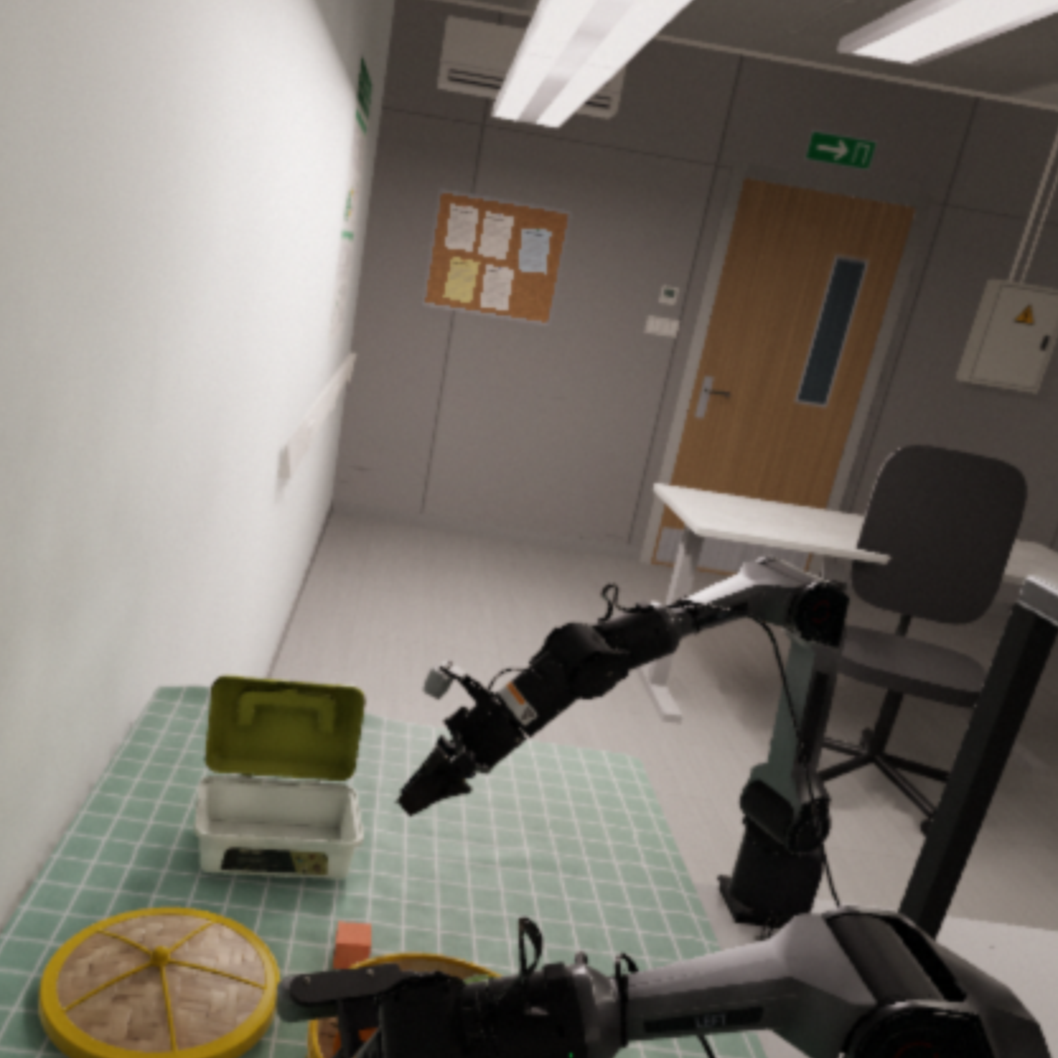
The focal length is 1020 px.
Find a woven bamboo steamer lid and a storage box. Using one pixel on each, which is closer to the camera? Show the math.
Woven bamboo steamer lid: pixel (164, 990), depth ≈ 91.3 cm
Storage box: pixel (250, 736), depth ≈ 124.4 cm
Comparison: 91.3 < 124.4
Closer to the camera: woven bamboo steamer lid
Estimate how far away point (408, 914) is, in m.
1.132
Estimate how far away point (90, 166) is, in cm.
97.7
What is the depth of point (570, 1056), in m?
0.548
